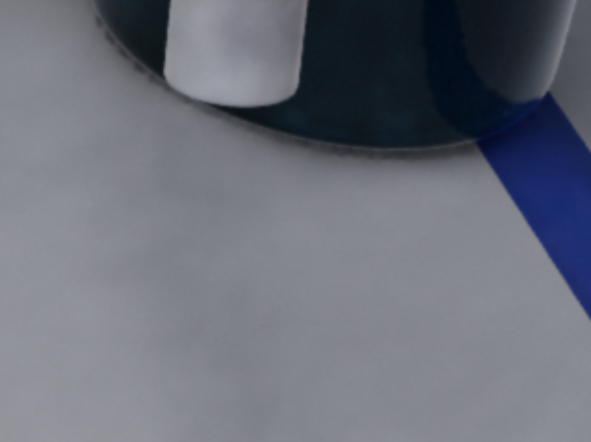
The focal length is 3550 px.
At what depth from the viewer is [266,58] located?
1.510ft

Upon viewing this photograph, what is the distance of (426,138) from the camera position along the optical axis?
67.6 cm

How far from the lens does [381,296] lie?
636 mm

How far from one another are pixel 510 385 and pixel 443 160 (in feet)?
0.237

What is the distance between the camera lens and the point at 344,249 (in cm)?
64.6

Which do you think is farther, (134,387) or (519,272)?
(519,272)

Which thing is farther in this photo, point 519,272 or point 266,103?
point 519,272

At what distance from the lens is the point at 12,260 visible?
2.033 feet

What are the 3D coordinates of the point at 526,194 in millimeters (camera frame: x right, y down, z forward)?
(44, -5, 677)

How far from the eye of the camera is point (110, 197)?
0.644m

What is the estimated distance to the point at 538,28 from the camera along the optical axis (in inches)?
26.70

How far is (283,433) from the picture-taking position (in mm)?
594

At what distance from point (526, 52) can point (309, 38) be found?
46 millimetres

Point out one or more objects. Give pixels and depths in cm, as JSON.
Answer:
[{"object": "marker", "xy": [220, 58], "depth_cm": 45.9}]

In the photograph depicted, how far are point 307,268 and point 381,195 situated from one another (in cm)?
3.3

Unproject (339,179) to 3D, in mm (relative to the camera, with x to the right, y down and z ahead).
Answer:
(8, -8, 666)

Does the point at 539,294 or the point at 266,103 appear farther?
the point at 539,294

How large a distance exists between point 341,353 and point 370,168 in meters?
0.064
